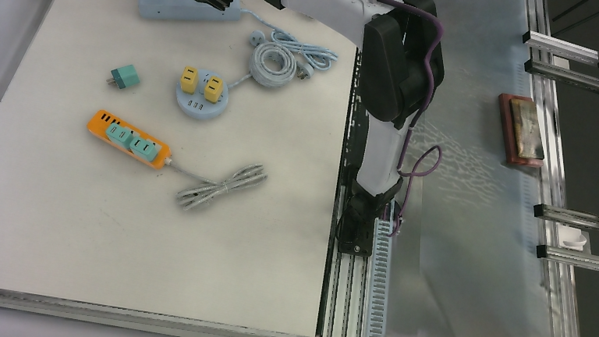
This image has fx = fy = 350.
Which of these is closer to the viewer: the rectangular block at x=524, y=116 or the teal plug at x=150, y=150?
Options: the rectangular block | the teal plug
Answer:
the teal plug
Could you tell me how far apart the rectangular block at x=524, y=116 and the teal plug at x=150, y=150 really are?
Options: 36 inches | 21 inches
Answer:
36 inches
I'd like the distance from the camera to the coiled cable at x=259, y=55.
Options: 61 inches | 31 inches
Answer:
31 inches
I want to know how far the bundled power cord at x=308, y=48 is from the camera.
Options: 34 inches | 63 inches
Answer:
34 inches
